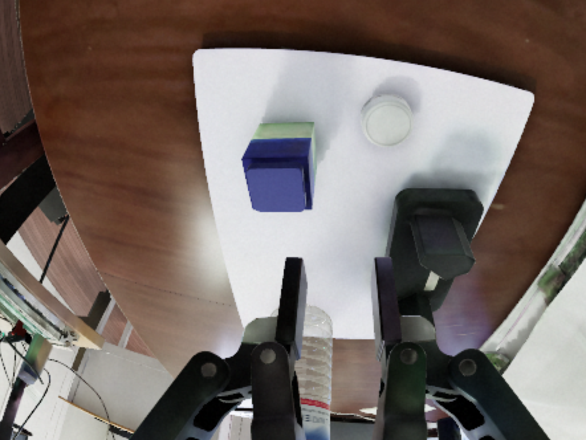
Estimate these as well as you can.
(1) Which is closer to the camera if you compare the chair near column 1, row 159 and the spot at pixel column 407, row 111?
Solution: the spot at pixel column 407, row 111
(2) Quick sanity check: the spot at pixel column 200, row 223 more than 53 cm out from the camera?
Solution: no
